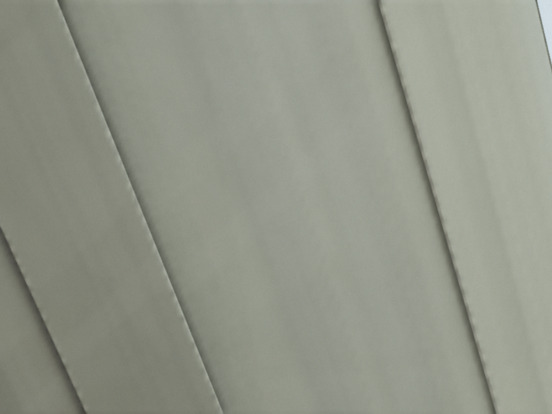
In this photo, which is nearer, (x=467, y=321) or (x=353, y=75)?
(x=353, y=75)

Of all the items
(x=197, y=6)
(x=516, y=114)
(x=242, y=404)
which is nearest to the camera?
(x=197, y=6)

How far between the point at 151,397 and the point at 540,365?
0.326 metres

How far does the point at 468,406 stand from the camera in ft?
1.873

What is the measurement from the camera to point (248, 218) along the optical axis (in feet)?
1.689

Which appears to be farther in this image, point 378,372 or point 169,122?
point 378,372

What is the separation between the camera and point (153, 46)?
0.479m

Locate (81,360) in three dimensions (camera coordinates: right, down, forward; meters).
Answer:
(-0.154, 0.121, 0.518)

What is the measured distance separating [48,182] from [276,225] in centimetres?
17.5

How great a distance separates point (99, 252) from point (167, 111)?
0.119m

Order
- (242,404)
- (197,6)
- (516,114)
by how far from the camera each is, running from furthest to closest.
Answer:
(242,404) → (516,114) → (197,6)

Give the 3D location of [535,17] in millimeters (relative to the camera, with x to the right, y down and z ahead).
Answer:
(194, -142, 495)

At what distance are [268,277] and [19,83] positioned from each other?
237 mm

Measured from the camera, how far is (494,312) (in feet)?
1.789

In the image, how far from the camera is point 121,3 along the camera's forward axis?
0.471 m

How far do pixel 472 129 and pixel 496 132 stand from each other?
0.79 inches

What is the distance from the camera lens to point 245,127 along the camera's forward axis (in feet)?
1.637

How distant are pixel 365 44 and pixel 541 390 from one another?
0.329 m

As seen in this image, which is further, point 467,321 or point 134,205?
point 467,321

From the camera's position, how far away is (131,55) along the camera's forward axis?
1.572ft

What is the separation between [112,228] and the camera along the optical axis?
1.633 ft

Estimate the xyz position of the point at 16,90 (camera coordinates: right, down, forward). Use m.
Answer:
(-0.186, -0.083, 0.469)

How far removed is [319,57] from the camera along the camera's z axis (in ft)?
1.619
